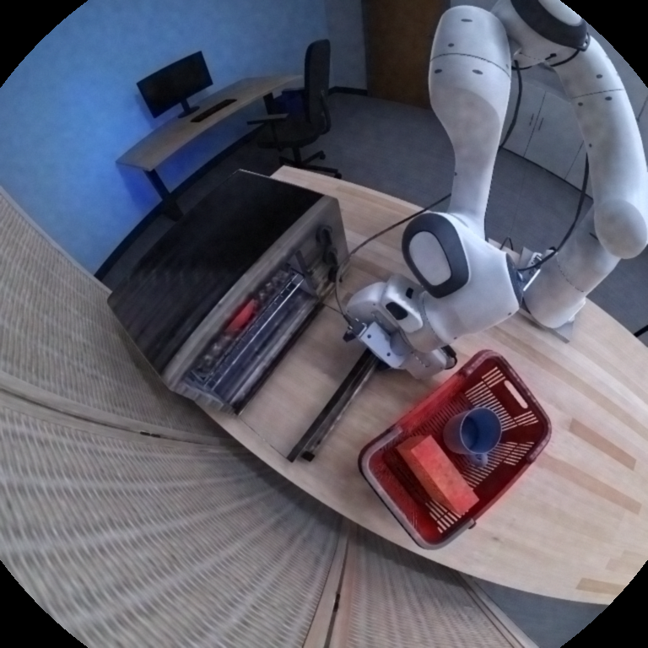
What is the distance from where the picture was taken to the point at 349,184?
0.789 m

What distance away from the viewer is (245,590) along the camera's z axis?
0.202 m

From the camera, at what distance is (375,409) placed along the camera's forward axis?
0.507m

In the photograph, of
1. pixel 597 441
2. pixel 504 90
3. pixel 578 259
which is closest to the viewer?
pixel 504 90

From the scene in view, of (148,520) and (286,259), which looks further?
(286,259)

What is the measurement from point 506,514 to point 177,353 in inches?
26.13

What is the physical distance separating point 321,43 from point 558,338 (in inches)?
71.42

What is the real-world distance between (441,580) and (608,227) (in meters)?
0.839

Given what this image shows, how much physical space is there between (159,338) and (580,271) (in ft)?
2.429

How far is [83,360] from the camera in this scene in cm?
33.2

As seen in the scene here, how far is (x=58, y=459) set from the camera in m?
0.168

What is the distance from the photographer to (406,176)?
1921 mm

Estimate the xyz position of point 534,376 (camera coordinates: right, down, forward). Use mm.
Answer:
(467, 117, 481)

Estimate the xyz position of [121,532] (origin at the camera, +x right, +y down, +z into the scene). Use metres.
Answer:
(-0.198, 0.205, 0.163)

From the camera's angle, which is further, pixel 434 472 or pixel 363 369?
pixel 363 369

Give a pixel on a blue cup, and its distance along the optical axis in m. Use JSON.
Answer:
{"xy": [481, 440], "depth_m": 0.420}

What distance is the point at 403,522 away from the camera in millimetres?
291

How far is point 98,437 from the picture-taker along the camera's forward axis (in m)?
0.265

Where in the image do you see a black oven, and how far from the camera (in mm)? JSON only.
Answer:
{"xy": [257, 256], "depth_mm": 406}

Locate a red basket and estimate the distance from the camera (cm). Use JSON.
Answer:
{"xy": [496, 485], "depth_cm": 31.4}
